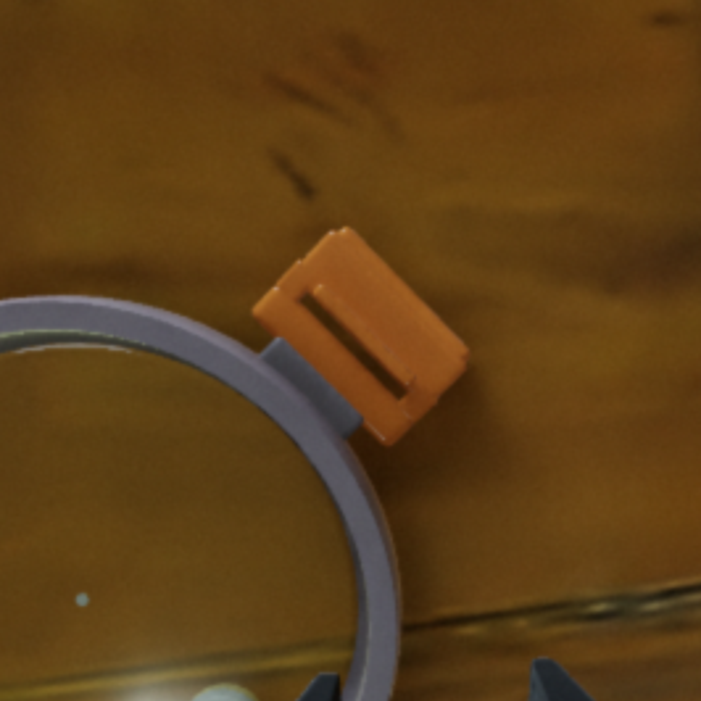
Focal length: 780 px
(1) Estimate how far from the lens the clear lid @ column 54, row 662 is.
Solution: 0.154 m
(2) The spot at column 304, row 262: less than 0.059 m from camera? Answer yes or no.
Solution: No
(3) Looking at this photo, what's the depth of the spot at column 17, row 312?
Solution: 0.140 m
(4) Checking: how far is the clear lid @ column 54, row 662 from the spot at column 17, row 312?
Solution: 0.069 m
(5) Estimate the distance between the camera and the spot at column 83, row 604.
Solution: 0.152 m
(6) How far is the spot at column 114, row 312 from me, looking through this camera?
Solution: 0.139 m
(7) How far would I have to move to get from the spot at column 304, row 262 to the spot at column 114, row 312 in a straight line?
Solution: 0.034 m
